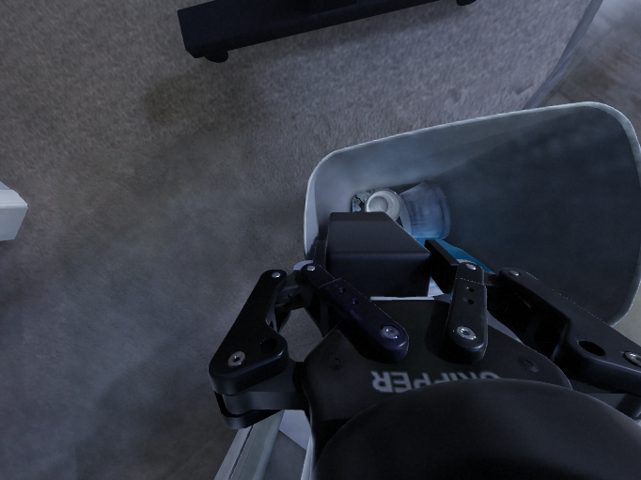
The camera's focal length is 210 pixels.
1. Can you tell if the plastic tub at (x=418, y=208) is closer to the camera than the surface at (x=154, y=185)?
yes
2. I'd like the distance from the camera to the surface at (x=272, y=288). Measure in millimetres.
102mm
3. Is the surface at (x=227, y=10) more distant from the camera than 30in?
no
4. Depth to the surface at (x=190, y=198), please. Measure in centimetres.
54.2cm
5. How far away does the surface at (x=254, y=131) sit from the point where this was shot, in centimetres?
48.3cm
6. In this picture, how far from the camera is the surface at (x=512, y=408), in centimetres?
3.3cm
